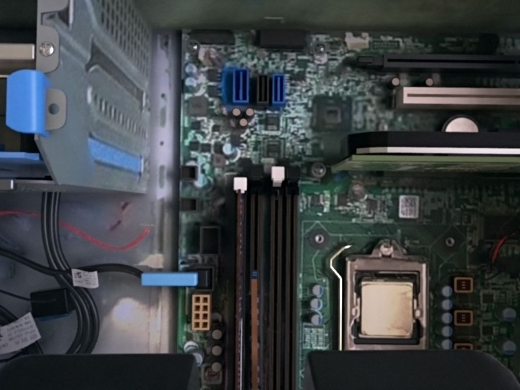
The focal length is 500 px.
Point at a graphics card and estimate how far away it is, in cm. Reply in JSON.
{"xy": [390, 152], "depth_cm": 21.8}
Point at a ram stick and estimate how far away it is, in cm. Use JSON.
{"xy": [256, 333], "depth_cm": 12.9}
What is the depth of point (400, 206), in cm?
28.8
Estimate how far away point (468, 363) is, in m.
0.048
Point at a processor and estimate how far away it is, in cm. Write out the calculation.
Position in the image: (390, 311)
Endpoints: (386, 271), (386, 338)
Span in the image = 338 - 271 = 67 px
Real span ≈ 3.8 cm
Distance = focal length · real span / span in the image = 500 · 3.8 / 67 = 28.4 cm
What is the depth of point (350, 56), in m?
0.290
